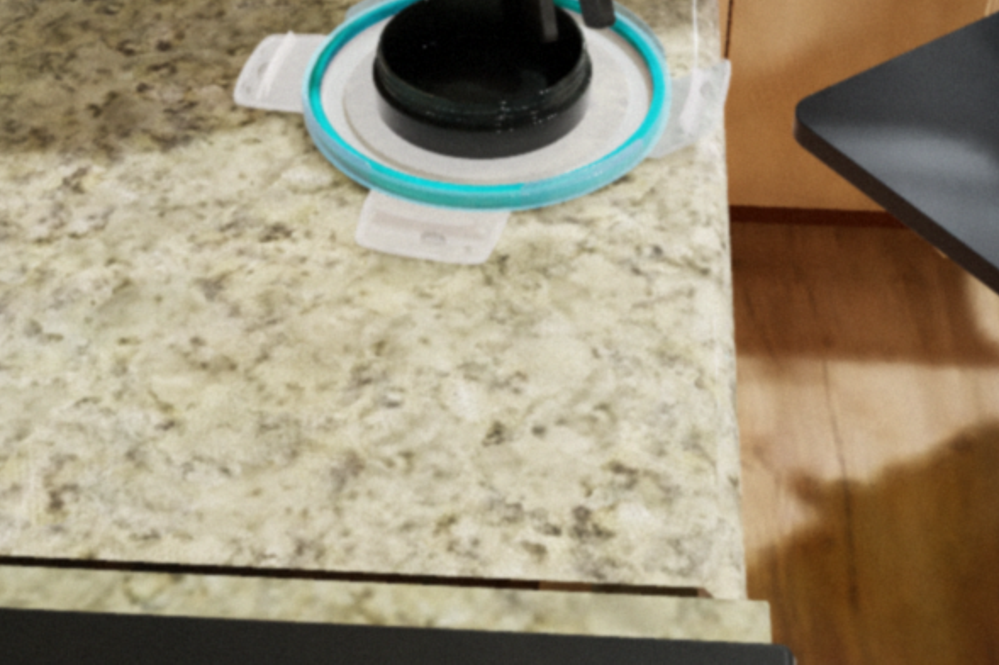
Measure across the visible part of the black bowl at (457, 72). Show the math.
Actual span ≈ 9.5 cm
Edges: (371, 73), (591, 73)
Apparent span = 591 - 371 = 220 px
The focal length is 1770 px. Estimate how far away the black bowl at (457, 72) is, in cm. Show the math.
Depth = focal length · actual span / apparent span = 1770 · 9.5 / 220 = 76.4 cm
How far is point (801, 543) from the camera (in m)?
1.68
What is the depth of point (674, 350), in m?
0.67
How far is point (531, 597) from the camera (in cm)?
57.4
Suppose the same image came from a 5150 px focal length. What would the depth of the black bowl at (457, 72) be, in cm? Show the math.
Depth = focal length · actual span / apparent span = 5150 · 9.5 / 220 = 222.4 cm
